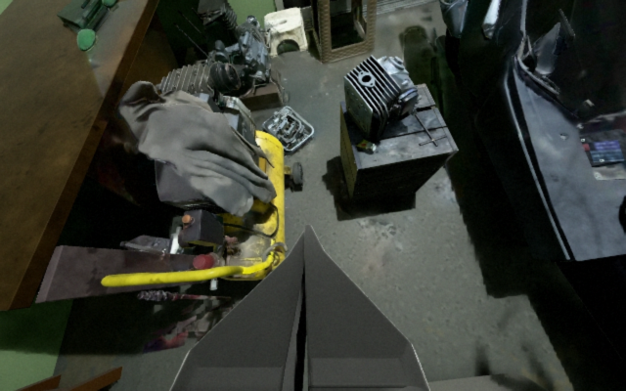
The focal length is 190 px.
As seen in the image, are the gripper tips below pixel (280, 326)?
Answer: no
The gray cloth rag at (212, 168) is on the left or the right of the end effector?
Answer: left
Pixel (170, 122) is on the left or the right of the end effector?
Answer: left
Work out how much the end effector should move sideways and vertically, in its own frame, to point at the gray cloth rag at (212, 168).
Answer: left by 0.209 m; down by 0.077 m
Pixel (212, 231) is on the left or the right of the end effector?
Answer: left
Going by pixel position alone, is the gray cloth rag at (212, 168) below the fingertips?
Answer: no
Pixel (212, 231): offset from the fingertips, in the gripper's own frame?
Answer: left by 0.231 m; down by 0.219 m; forward by 0.258 m
